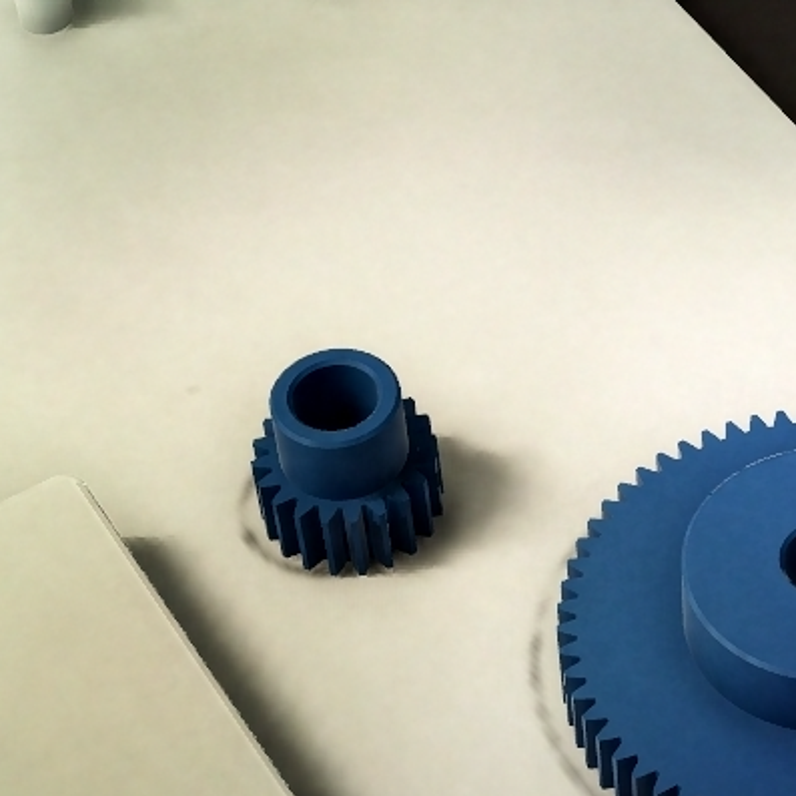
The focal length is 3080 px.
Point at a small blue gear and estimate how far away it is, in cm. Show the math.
Position in the image: (363, 464)
Edges: (323, 351), (367, 569)
Span in the image = √((367 - 323)² + (569 - 351)²) = 222 px
True span ≈ 2.7 cm
Depth = focal length × true span / span in the image = 3080 × 2.7 / 222 = 37.5 cm
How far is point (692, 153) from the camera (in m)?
0.418
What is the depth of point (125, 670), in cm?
34.8
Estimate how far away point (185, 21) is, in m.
0.437
